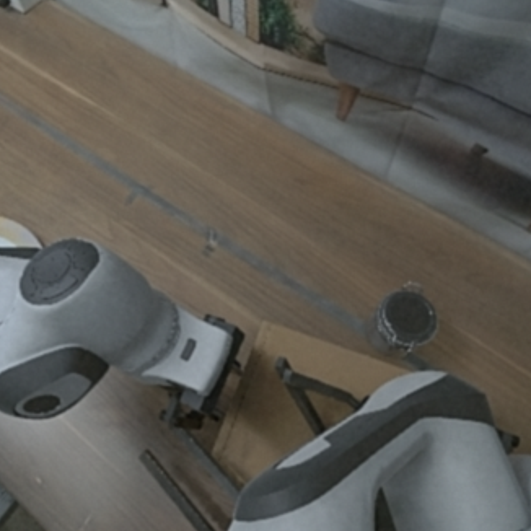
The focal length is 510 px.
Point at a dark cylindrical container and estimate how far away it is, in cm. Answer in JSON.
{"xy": [409, 328], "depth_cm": 67.6}
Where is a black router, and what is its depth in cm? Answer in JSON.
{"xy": [297, 391], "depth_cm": 55.9}
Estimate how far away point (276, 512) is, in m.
0.258
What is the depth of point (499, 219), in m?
0.795
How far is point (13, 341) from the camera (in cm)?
43.3
